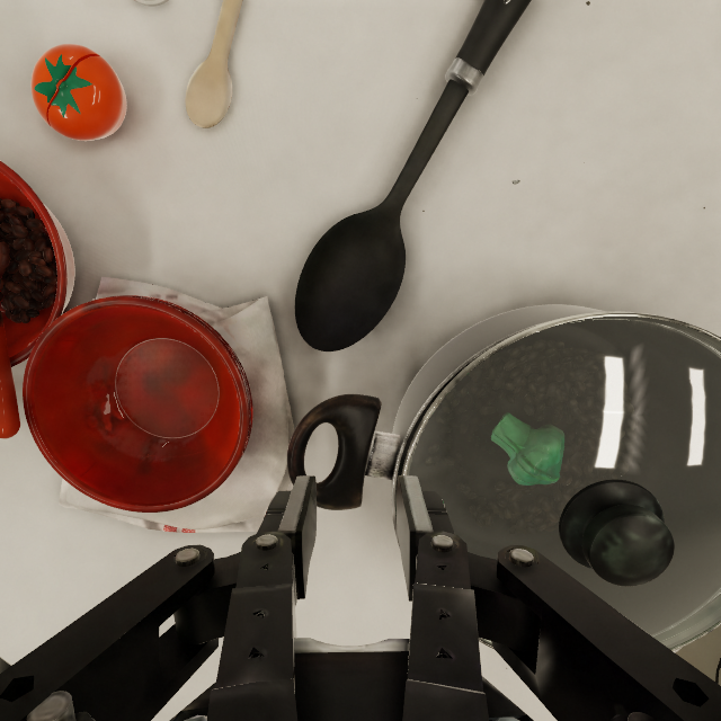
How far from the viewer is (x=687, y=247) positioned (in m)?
0.362

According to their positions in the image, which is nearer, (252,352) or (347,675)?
(347,675)

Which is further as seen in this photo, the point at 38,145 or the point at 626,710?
the point at 38,145

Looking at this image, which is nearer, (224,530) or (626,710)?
(626,710)

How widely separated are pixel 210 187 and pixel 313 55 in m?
0.123

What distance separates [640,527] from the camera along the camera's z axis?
24.1cm

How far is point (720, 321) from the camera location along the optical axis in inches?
14.74

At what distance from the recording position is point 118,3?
0.332 metres

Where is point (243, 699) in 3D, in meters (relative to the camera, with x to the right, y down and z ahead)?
(-0.017, 0.049, 0.066)

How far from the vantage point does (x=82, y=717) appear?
0.078 meters

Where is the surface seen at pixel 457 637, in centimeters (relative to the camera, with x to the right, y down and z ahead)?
(1.7, 4.8, 8.0)

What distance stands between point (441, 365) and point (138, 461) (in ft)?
0.845

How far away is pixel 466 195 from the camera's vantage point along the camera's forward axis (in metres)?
0.356

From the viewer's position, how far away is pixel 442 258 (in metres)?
0.368

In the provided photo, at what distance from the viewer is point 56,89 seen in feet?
1.000

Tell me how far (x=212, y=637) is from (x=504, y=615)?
0.225ft

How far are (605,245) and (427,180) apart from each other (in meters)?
0.150
